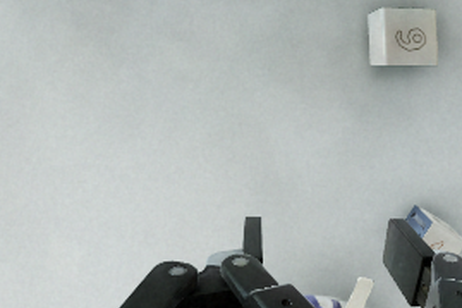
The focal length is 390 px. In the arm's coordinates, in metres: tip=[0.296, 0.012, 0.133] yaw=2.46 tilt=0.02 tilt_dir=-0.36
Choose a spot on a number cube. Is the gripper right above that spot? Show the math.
Number cube: pixel (395, 28)
Spot straight below the gripper: (305, 187)
Offset right in the picture ≈ 0.038 m
Offset up in the picture ≈ 0.095 m
Picture right, in the arm's axes = (cos(yaw), sin(yaw)) = (cos(2.46), sin(2.46)) = (-0.777, 0.630)
Picture up, in the arm's axes = (-sin(yaw), cos(yaw)) = (-0.630, -0.777)
Move = offset right × picture right + offset up × picture up = 0.038 × (-0.777, 0.630) + 0.095 × (-0.630, -0.777) = (-0.089, -0.050) m
New position = tip + move = (0.296, 0.012) + (-0.089, -0.050) = (0.207, -0.038) m
Distance to move = √((-0.089)² + (-0.050)²) = 0.102 m
Lined up (within 0.02 m)? 0.102 ≥ 0.02, so no
